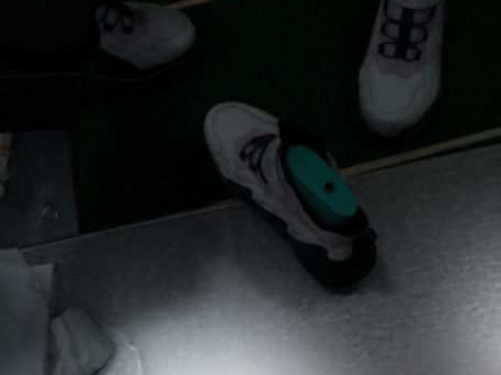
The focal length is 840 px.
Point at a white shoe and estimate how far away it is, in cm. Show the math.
Location: (384, 106)
Edges: (366, 52), (442, 57)
Span in pixels = √((442 − 366)² + (57 − 52)²) = 76 px
Actual span ≈ 9.6 cm
Depth = focal length × actual span / span in pixels = 840 × 9.6 / 76 = 106.1 cm
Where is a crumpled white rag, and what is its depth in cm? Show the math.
Location: (87, 349)
Edges: (49, 350), (111, 353)
Span in pixels = √((111 − 49)² + (353 − 350)²) = 62 px
Actual span ≈ 6.8 cm
Depth = focal length × actual span / span in pixels = 840 × 6.8 / 62 = 92.1 cm
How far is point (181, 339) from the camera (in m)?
0.914
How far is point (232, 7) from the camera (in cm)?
114.8
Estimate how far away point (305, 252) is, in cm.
90.0
